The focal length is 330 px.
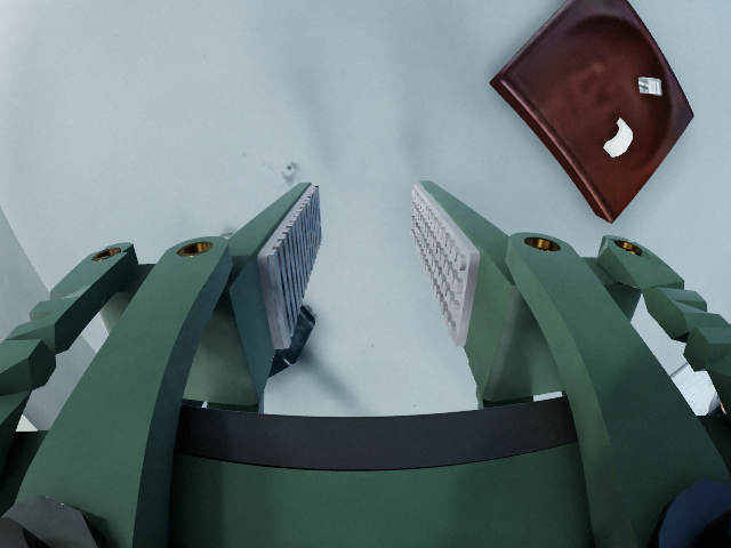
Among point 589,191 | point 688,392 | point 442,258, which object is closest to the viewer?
point 442,258

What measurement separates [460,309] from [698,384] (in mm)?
455

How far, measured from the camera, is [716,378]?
1.8 cm

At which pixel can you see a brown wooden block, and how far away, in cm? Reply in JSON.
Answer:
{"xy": [551, 88], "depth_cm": 11.7}

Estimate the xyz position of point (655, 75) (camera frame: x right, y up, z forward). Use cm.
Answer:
(15.8, 10.8, 10.3)

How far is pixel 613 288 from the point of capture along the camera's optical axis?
1.68 inches

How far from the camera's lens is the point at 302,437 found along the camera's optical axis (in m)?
0.023

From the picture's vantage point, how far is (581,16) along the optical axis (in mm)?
97

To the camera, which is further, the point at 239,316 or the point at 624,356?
the point at 239,316

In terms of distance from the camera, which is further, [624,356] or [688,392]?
[688,392]

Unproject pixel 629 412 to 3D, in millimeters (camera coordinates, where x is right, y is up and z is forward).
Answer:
(19, -10, 16)

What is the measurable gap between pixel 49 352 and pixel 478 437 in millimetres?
45

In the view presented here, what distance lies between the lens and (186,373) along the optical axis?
2.6 centimetres

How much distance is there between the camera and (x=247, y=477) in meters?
0.019

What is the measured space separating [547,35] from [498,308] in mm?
143

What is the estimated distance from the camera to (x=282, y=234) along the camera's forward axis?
0.217 feet

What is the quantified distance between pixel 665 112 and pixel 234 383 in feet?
0.752

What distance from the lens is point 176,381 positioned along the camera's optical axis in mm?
24
